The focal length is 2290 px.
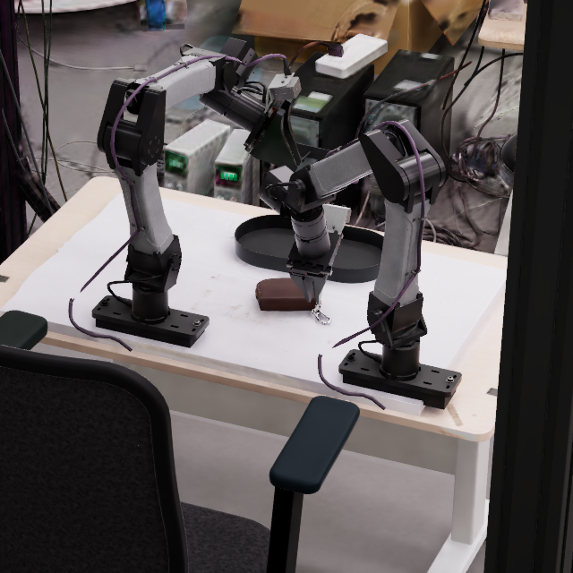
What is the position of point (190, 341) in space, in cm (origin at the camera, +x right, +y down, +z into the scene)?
(-16.5, 9.4, 392.9)

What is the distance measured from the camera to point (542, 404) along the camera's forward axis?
2.313m

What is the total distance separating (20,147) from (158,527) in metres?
2.126

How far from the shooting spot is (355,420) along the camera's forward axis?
12.018 feet

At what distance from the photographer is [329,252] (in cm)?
394.3

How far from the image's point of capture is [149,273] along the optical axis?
12.891 ft

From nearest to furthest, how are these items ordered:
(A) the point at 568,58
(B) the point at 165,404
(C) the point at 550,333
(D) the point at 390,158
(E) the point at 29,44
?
(A) the point at 568,58
(C) the point at 550,333
(B) the point at 165,404
(D) the point at 390,158
(E) the point at 29,44

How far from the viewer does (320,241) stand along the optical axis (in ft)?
12.817

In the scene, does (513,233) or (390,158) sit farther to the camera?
(390,158)

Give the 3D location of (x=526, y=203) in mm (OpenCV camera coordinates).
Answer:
(233, -80, 2222)

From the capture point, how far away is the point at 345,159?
3.727 m

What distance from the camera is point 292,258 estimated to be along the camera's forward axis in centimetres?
394.8

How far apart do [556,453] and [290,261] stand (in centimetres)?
165.5

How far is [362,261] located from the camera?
4203 millimetres

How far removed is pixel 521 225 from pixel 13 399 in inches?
46.26

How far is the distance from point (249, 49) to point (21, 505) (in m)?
1.032

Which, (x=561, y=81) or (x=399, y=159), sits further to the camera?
(x=399, y=159)

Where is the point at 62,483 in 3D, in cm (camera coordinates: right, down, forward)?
(-32.2, 28.3, 328.9)

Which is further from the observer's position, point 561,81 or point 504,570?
point 504,570

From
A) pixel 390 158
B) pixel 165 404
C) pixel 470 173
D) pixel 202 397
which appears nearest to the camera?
pixel 165 404

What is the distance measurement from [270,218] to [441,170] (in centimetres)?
71.3

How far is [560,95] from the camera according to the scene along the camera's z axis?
2.148 metres

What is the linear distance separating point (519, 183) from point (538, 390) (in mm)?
227
